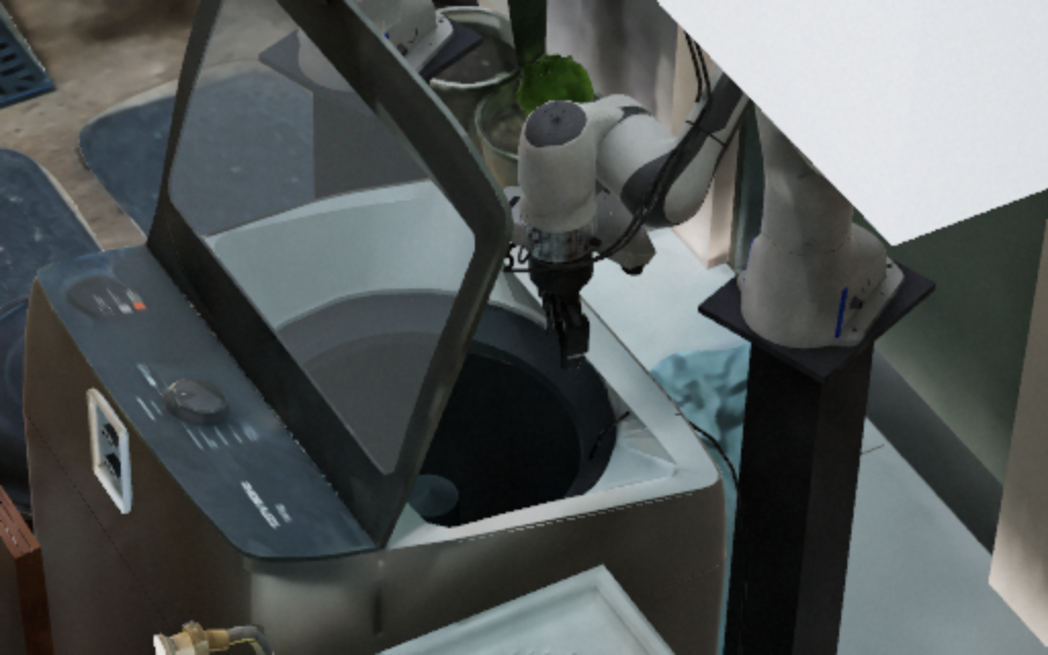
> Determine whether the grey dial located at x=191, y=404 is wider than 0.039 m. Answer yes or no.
yes
